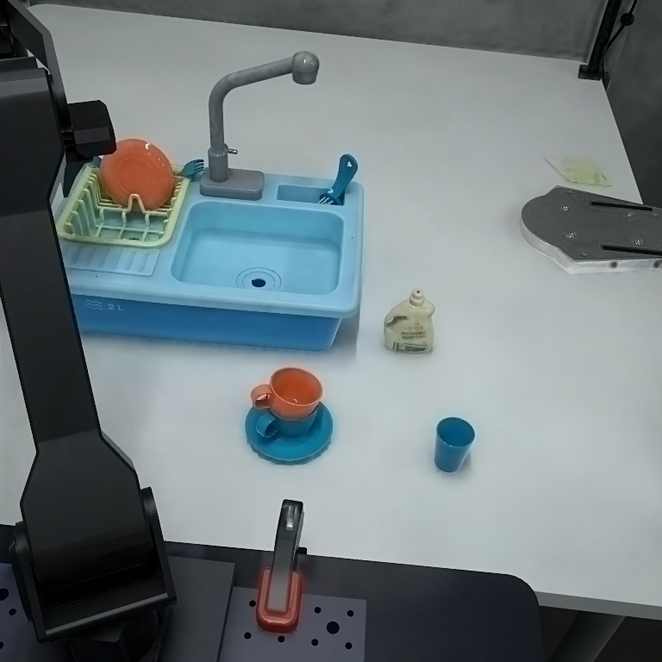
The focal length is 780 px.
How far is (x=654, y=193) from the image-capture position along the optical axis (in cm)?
184.8

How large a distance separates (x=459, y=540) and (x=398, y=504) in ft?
0.235

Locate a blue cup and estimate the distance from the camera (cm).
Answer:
[448,452], 82.6 cm

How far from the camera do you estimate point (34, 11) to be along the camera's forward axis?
1.629m

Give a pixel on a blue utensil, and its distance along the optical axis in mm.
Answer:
(333, 193), 1049 mm

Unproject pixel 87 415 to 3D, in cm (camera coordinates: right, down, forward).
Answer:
(-14.7, 5.1, 47.1)

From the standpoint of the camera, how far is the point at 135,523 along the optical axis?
47.1 cm

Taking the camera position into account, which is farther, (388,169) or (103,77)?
(103,77)

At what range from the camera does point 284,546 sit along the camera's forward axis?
61.3cm

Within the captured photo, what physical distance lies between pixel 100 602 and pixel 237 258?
2.017ft

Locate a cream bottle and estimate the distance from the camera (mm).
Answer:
(402, 338), 962 mm

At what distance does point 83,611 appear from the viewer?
18.71 inches

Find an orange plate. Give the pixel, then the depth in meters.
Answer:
(121, 168), 1.027 meters

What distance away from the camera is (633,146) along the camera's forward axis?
1.768 m

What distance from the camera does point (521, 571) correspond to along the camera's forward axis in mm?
777

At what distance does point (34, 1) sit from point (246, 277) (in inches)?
41.17

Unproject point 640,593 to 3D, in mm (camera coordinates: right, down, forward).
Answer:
(304, 258, 767)

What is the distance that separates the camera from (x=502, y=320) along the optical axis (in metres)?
1.039

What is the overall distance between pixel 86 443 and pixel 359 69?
122.9 cm

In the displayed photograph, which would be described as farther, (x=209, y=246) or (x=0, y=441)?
(x=209, y=246)

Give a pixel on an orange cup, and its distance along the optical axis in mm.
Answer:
(304, 389), 873 mm

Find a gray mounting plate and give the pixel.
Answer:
(602, 222)

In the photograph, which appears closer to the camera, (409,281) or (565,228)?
(409,281)
